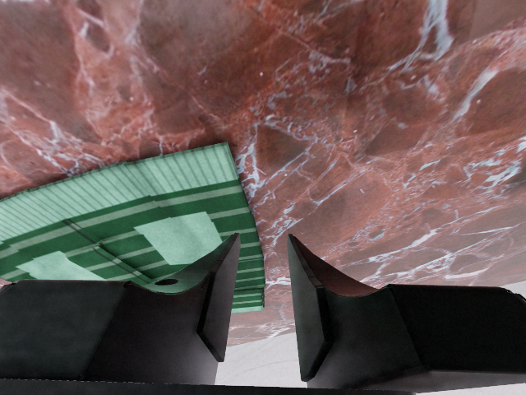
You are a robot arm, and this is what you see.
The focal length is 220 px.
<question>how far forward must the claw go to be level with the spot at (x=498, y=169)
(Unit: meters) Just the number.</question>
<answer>0.071</answer>
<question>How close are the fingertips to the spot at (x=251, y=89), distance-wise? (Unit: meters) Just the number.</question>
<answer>0.086</answer>
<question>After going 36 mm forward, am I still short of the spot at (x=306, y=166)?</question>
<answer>Yep</answer>
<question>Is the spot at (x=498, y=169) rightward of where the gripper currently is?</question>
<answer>Yep</answer>
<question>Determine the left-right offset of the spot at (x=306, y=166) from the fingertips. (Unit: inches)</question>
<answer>right by 1.3</answer>
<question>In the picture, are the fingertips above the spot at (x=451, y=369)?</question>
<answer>Yep</answer>
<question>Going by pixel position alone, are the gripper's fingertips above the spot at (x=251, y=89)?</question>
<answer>Nope</answer>
